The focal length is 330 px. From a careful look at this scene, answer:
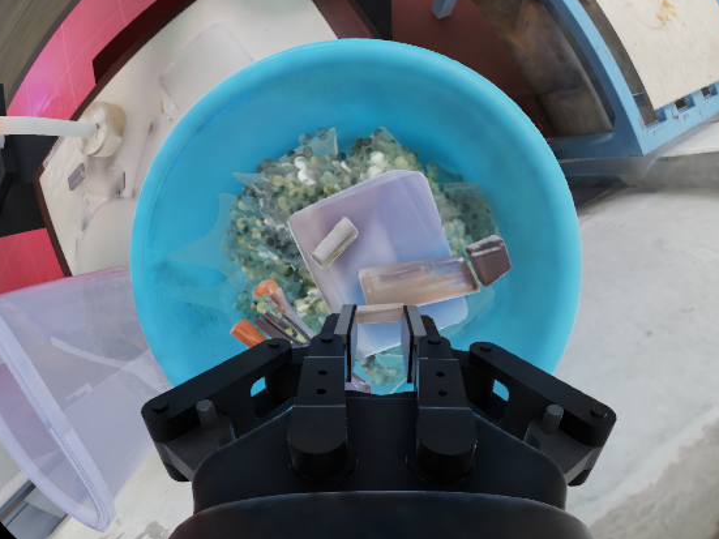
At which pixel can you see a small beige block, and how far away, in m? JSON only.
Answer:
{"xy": [373, 317], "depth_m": 0.156}

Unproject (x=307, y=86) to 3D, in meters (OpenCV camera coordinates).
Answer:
(-0.027, -0.093, 0.148)

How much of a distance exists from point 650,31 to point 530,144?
1.551 ft

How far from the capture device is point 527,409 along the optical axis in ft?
0.273

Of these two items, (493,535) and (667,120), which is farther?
(667,120)

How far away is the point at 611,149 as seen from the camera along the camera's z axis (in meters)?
0.377

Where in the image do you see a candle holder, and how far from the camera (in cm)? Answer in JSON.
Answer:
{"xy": [99, 118], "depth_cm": 22.1}

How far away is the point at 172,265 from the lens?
183 millimetres

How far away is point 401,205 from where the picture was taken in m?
0.157

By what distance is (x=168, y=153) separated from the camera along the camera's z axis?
0.146 meters

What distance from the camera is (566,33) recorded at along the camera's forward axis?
1.035ft

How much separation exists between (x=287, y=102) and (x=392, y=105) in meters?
0.057

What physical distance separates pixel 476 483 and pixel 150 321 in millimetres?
190

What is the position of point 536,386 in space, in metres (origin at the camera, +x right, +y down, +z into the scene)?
(0.052, 0.035, 0.083)

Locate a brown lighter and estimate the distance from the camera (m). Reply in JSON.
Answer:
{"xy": [376, 281], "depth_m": 0.160}

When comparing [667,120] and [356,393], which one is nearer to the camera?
[356,393]

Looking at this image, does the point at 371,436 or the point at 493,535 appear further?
the point at 371,436

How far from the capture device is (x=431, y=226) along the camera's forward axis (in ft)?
0.520

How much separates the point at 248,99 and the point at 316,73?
3.7cm

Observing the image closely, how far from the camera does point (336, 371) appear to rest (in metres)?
0.088

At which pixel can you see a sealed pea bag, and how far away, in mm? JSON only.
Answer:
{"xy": [277, 185], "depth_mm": 188}

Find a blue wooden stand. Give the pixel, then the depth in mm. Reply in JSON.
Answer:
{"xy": [636, 138], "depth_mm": 308}
